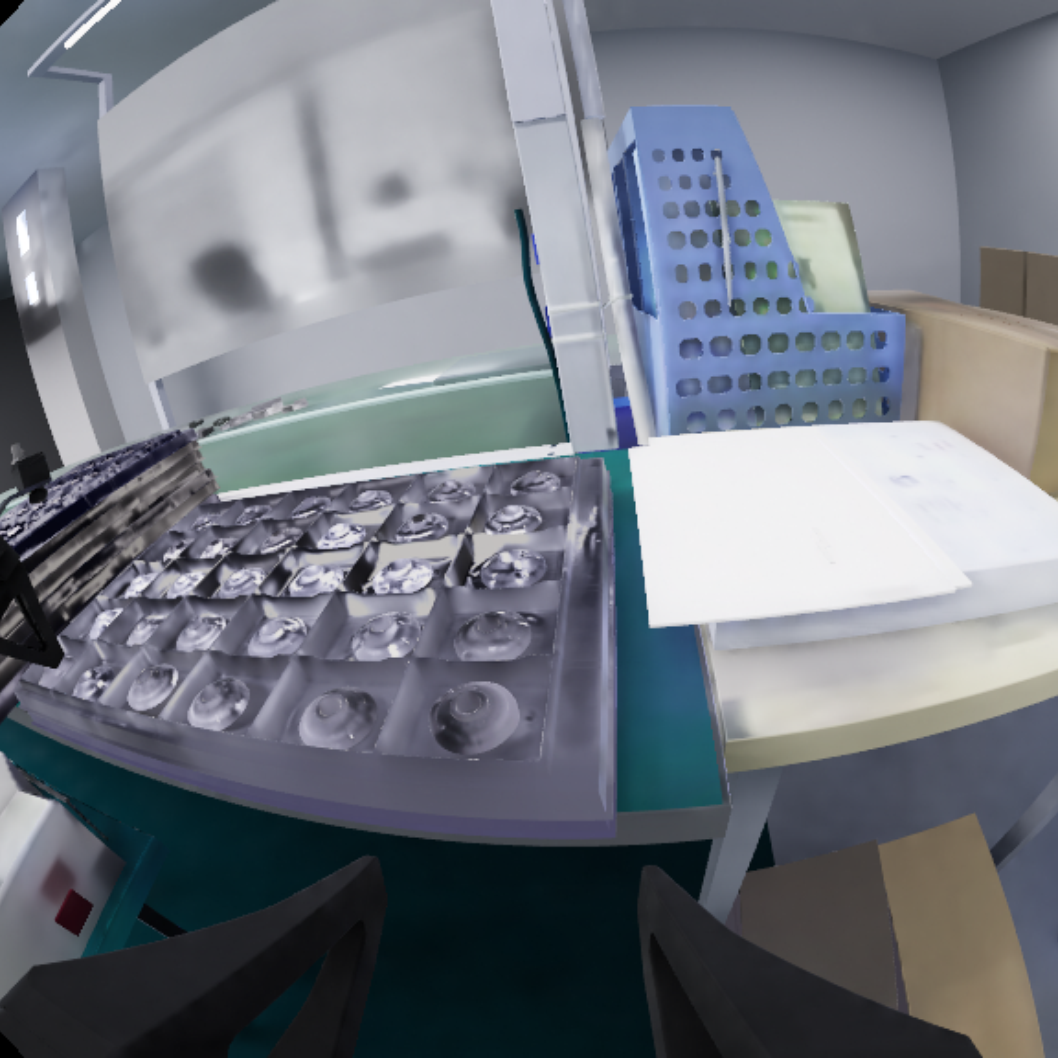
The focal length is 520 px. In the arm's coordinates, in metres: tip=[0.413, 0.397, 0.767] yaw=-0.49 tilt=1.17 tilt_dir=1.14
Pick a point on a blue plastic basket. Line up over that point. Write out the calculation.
Blue plastic basket: pixel (665, 342)
Where the gripper would land: (627, 1052)
Error right in the image ≈ 0.111 m
Error up in the image ≈ 0.393 m
Image right, in the arm's axes = (cos(yaw), sin(yaw)) = (cos(-0.49), sin(-0.49)) = (0.882, -0.471)
Image up, in the arm's axes = (-sin(yaw), cos(yaw)) = (0.471, 0.882)
Move = error right × image right + error up × image up = 0.111 × (0.882, -0.471) + 0.393 × (0.471, 0.882) = (0.283, 0.294) m
New position = tip + move = (0.413, 0.397) + (0.283, 0.294) = (0.696, 0.691) m
Distance to move = √(0.283² + 0.294²) = 0.408 m
Lined up before moving (within 0.02 m)? 0.408 ≥ 0.02, so no
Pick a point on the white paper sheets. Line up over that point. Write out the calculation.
White paper sheets: pixel (765, 513)
Where the gripper would land: (627, 1052)
Error right in the image ≈ 0.127 m
Error up in the image ≈ 0.205 m
Image right, in the arm's axes = (cos(yaw), sin(yaw)) = (cos(-0.49), sin(-0.49)) = (0.882, -0.471)
Image up, in the arm's axes = (-sin(yaw), cos(yaw)) = (0.471, 0.882)
Move = error right × image right + error up × image up = 0.127 × (0.882, -0.471) + 0.205 × (0.471, 0.882) = (0.209, 0.121) m
New position = tip + move = (0.413, 0.397) + (0.209, 0.121) = (0.622, 0.518) m
Distance to move = √(0.209² + 0.121²) = 0.241 m
Lined up before moving (within 0.02 m)? 0.241 ≥ 0.02, so no
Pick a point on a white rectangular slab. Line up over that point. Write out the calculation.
White rectangular slab: pixel (1009, 533)
Where the gripper would land: (627, 1052)
Error right in the image ≈ 0.275 m
Error up in the image ≈ 0.148 m
Image right, in the arm's axes = (cos(yaw), sin(yaw)) = (cos(-0.49), sin(-0.49)) = (0.882, -0.471)
Image up, in the arm's axes = (-sin(yaw), cos(yaw)) = (0.471, 0.882)
Move = error right × image right + error up × image up = 0.275 × (0.882, -0.471) + 0.148 × (0.471, 0.882) = (0.312, 0.001) m
New position = tip + move = (0.413, 0.397) + (0.312, 0.001) = (0.725, 0.398) m
Distance to move = √(0.312² + 0.001²) = 0.312 m
Lined up before moving (within 0.02 m)? 0.312 ≥ 0.02, so no
